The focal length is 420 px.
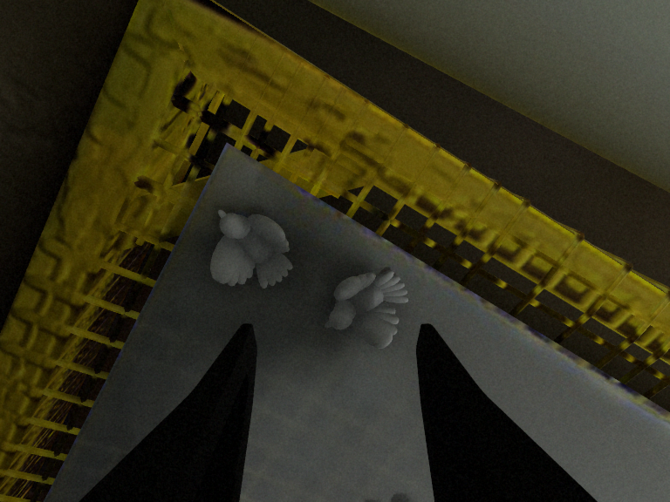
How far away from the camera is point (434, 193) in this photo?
0.492ft

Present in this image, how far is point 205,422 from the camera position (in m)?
0.090

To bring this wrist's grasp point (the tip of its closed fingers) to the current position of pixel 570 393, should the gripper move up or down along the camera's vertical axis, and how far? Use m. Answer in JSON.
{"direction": "down", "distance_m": 0.033}

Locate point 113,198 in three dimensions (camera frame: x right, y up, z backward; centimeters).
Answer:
(-7.8, 1.9, -15.0)

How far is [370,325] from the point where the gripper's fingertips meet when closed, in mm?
28

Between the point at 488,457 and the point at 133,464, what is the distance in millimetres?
68

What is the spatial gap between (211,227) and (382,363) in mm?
89

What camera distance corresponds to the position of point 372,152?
0.479 ft

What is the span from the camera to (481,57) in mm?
120

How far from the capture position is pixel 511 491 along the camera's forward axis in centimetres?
7.4

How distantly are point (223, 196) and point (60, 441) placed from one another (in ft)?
0.437

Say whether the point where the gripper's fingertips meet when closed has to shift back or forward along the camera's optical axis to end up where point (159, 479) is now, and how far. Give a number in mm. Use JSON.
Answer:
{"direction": "back", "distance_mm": 59}

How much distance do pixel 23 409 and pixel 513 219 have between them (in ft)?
0.685

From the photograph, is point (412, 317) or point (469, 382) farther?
point (412, 317)

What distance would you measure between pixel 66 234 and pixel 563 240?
0.182m

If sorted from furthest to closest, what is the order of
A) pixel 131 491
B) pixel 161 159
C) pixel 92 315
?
pixel 92 315 → pixel 161 159 → pixel 131 491

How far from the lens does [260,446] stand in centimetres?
19.2

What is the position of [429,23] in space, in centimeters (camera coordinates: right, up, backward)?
(2.6, 6.2, -11.6)

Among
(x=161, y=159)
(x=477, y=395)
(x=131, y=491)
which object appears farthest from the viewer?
(x=161, y=159)

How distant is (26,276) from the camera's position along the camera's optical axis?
158 mm

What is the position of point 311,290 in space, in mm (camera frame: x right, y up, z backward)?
(-9, -16, -168)

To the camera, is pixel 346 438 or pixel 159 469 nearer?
pixel 159 469

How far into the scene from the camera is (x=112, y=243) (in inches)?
6.17

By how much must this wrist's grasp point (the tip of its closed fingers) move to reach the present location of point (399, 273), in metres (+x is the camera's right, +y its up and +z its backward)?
(0.024, 0.019, -0.026)

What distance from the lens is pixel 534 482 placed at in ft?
0.249

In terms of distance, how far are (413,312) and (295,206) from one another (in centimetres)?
6.3

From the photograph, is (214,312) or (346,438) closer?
(214,312)
